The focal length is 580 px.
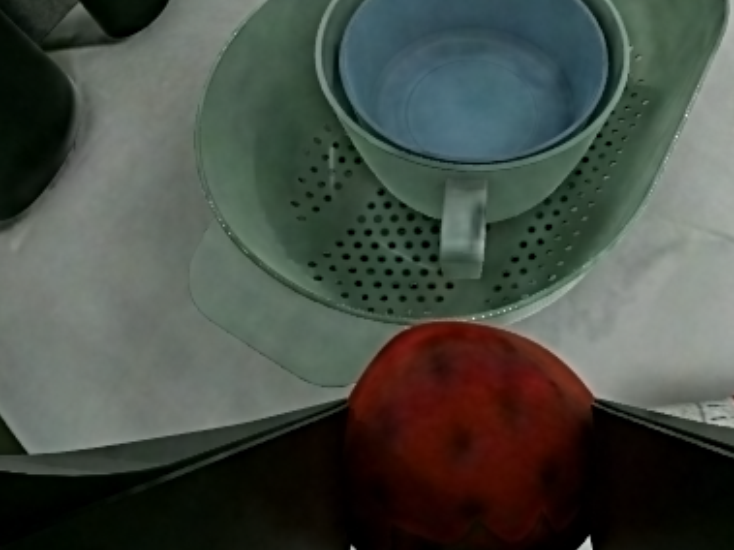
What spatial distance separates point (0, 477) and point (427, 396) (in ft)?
0.204

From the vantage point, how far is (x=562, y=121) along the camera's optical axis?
0.881 feet

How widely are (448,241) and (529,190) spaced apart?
5.2 centimetres

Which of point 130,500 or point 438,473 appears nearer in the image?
point 130,500

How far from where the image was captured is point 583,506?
7.5 centimetres

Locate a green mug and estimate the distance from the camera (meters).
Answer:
(456, 192), 0.212 meters

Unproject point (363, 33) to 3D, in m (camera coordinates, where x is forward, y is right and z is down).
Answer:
(0.252, -0.005, -0.110)

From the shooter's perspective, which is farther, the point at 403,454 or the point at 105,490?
the point at 403,454

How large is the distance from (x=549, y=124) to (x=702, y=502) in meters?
0.254

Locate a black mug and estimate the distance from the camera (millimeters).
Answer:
(0, 111), 283 millimeters

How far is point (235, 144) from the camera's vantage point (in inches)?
9.79

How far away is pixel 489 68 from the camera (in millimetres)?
282

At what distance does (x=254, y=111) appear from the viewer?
26.2 centimetres

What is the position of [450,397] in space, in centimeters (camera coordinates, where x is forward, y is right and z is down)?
(7.8, 1.1, 1.7)

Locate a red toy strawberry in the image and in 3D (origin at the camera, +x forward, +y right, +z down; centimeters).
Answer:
(475, 432), at (7.4, 1.4, 2.1)

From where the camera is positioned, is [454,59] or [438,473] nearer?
[438,473]

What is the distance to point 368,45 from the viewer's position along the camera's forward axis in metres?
0.261

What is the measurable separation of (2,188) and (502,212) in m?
0.295

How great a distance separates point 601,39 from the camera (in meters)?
0.221

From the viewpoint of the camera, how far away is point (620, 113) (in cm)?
28.9
